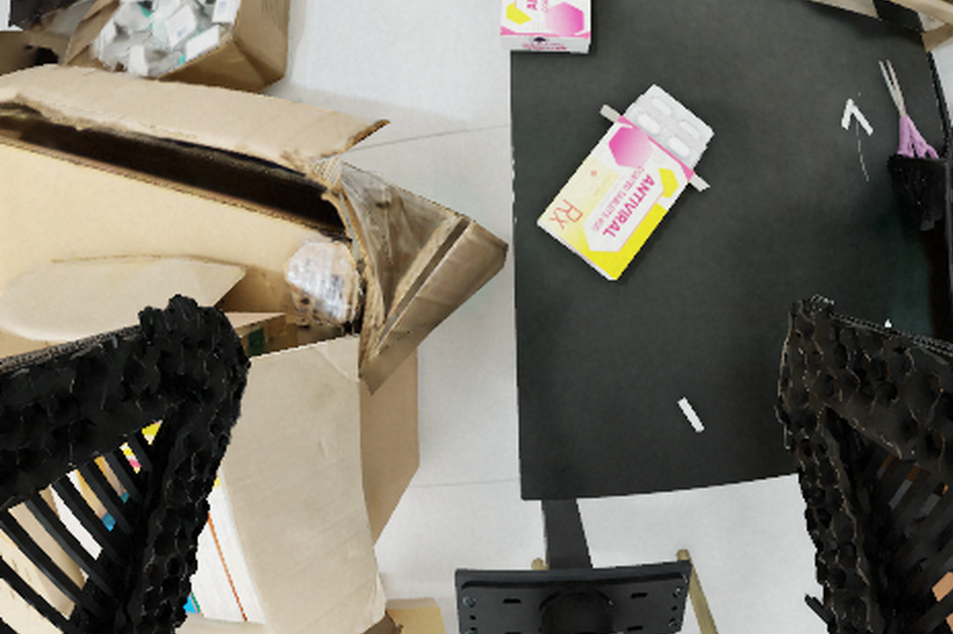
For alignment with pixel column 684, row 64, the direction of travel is right.
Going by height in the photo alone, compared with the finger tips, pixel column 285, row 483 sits lower.
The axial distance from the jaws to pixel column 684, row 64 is 36.2 cm.
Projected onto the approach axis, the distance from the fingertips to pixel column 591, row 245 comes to 26.4 cm.
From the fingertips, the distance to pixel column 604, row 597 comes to 38.1 cm.
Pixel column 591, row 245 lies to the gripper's right.
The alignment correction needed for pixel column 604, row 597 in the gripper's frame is 6.9 cm to the right and 35.4 cm down.
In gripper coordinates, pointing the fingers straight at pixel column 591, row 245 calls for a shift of 5.1 cm to the right and 9.9 cm down.
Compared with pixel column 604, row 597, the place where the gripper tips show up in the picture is higher.
